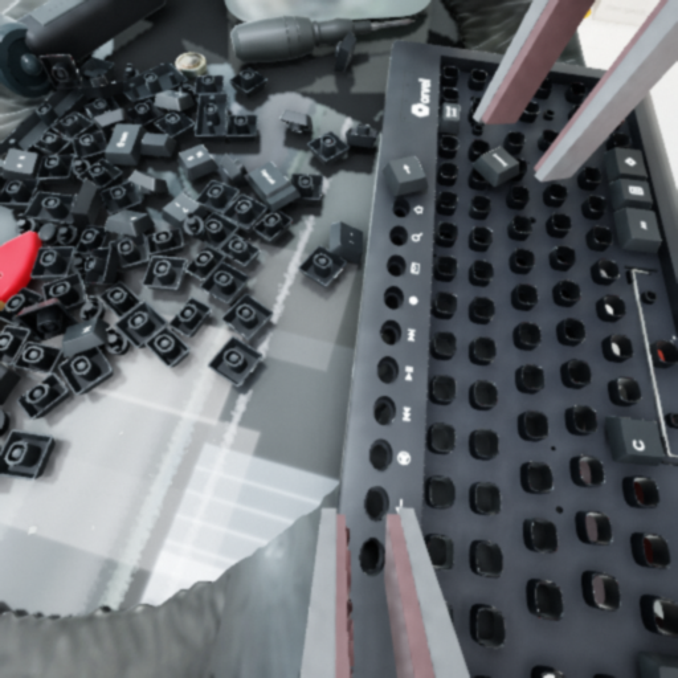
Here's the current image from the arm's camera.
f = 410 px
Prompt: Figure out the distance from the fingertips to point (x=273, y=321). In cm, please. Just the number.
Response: 11.8

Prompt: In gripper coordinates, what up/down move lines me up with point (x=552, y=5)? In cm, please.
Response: 14.2 up

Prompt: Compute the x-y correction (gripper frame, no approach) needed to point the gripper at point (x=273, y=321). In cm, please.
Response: 3.8 left; 3.4 up

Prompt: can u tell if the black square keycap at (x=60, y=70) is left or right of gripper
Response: left

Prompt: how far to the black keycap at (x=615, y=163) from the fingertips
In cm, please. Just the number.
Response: 22.8

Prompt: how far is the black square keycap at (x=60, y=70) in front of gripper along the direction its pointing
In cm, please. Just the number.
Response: 19.2

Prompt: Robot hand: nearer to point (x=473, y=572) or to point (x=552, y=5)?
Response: point (x=473, y=572)

